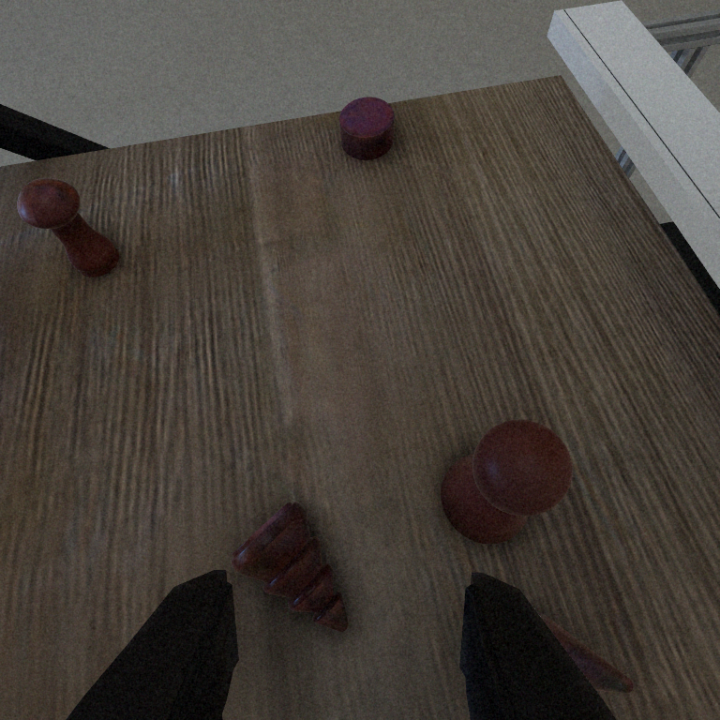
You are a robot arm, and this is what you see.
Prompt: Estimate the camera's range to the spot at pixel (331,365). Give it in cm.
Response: 23.6cm

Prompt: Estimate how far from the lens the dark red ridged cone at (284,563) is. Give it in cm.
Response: 17.0cm

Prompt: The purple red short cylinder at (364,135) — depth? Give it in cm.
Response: 28.7cm

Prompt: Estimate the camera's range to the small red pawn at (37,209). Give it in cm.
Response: 22.1cm

